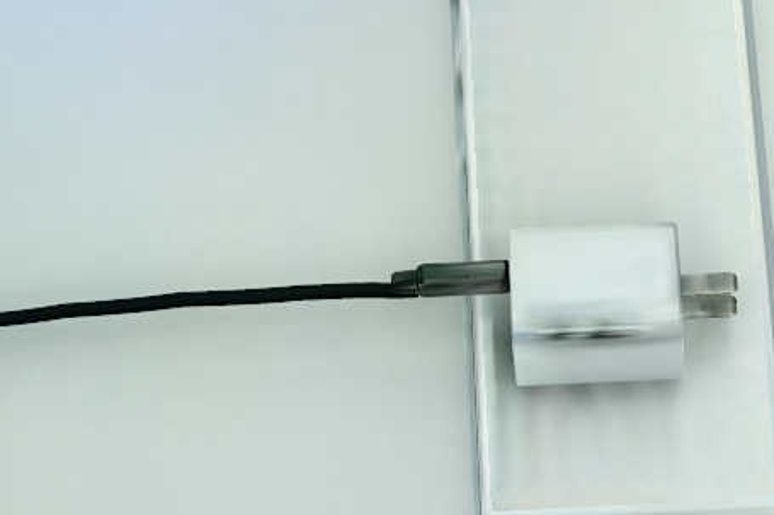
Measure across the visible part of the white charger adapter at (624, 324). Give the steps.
Real size ≈ 4.3 cm
Edges: (620, 224), (627, 380)
Apparent size = √((627 - 620)² + (380 - 224)²) = 156 px
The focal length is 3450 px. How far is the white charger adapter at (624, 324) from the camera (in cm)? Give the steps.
Depth = focal length × real size / apparent size = 3450 × 4.3 / 156 = 95.1 cm
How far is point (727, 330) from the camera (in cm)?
95.8
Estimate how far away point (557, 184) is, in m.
0.985
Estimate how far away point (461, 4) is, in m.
1.018
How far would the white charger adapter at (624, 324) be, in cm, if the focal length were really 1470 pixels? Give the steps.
Depth = focal length × real size / apparent size = 1470 × 4.3 / 156 = 40.5 cm
